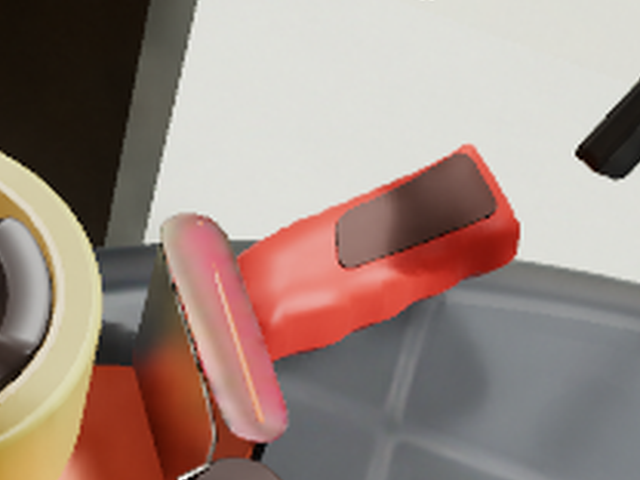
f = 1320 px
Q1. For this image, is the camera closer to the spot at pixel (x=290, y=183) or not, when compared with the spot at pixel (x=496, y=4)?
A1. Yes.

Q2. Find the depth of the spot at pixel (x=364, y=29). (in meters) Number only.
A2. 1.55

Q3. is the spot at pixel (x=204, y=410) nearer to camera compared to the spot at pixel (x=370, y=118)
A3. Yes.

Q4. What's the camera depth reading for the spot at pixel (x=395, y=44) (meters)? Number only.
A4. 1.55

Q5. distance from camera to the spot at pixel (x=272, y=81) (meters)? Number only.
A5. 1.46

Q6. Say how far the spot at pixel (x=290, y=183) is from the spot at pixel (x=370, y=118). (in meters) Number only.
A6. 0.14

